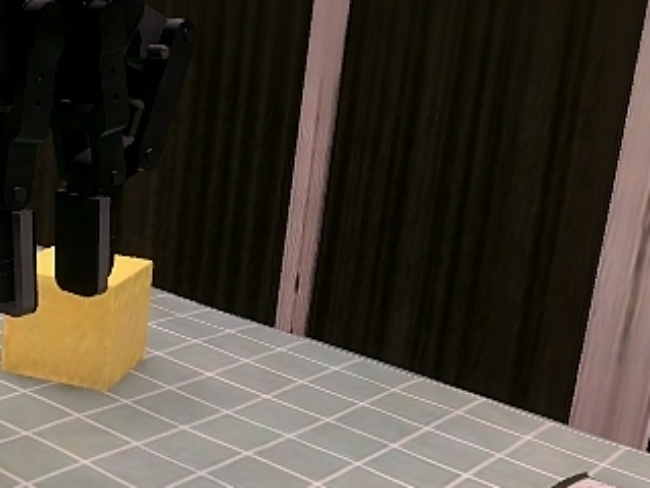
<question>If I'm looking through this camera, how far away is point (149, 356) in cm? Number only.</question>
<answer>72.3</answer>
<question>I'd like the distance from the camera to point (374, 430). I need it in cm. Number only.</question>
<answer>64.8</answer>
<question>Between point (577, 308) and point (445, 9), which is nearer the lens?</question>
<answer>point (577, 308)</answer>
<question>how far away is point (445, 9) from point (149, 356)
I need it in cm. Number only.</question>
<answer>48.9</answer>
